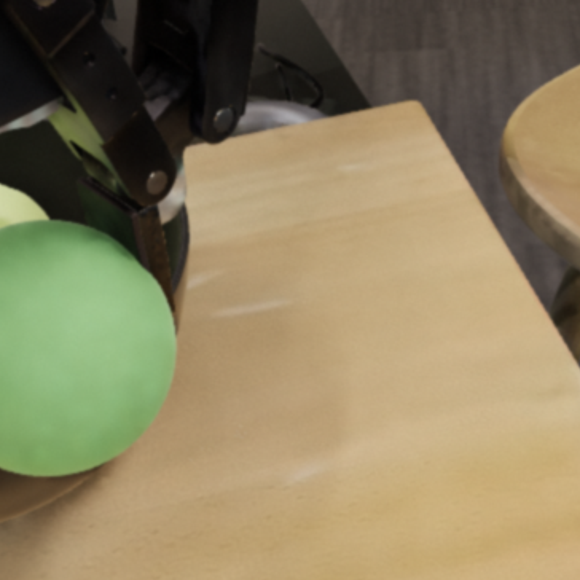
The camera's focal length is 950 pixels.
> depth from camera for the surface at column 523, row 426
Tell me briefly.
Roughly 12.5 inches.
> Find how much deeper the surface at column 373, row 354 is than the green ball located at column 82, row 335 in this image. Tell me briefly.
It's 5.9 inches deeper.
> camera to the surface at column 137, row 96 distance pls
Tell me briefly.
Maybe 7.3 inches.
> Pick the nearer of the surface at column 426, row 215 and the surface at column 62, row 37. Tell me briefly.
I'd say the surface at column 62, row 37.
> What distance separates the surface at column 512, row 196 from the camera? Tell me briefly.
I'd estimate 22.0 inches.
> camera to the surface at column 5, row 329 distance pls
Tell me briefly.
7.5 inches.
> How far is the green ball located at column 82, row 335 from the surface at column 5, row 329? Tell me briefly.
I get 0.6 inches.
